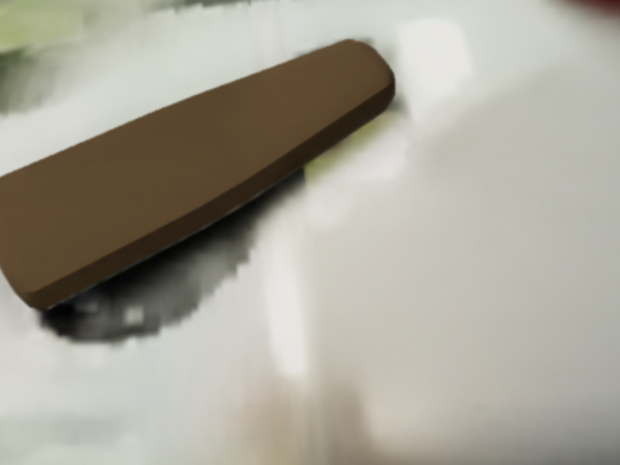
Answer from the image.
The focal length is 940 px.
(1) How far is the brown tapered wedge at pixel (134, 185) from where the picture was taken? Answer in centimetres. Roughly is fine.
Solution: 12 cm.
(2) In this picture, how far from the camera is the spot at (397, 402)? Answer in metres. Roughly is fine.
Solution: 0.11 m.
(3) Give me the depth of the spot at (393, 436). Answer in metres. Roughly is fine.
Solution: 0.11 m.
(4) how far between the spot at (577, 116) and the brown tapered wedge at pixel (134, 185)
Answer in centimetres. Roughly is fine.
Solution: 6 cm.
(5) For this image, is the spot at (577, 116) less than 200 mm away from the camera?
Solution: Yes.
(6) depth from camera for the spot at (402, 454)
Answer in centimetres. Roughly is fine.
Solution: 11 cm.
